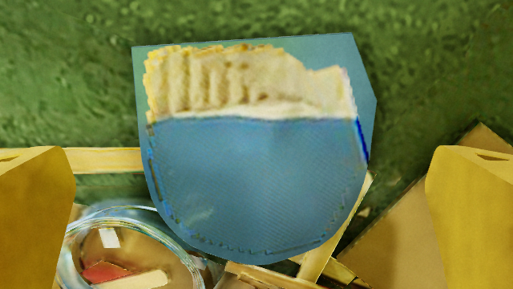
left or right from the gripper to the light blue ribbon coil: left
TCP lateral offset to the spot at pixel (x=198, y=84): 1.7 cm to the left
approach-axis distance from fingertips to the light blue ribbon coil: 1.9 cm
